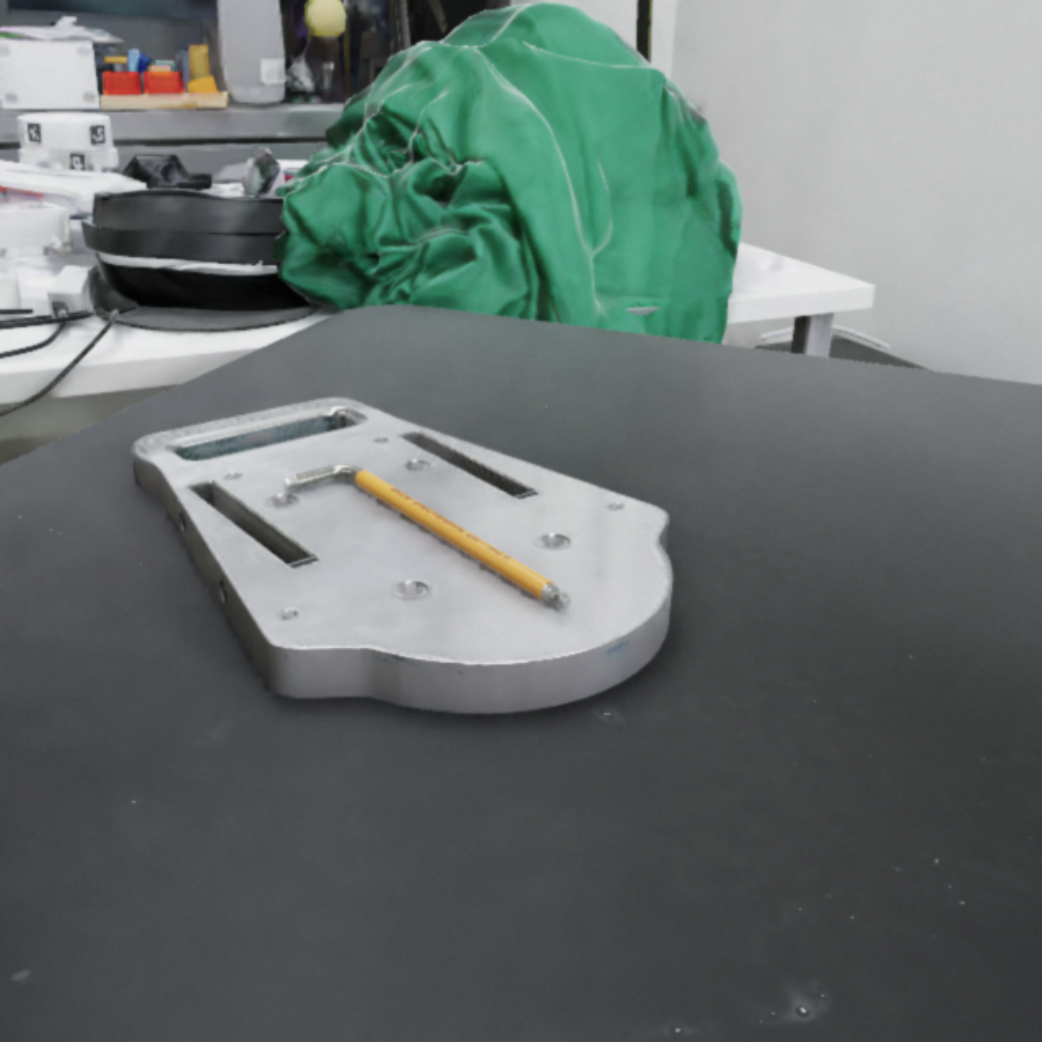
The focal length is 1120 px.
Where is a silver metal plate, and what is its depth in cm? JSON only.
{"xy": [287, 569], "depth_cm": 43.1}
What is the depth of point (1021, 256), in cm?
165.9
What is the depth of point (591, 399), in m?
0.69
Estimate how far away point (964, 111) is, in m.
1.71
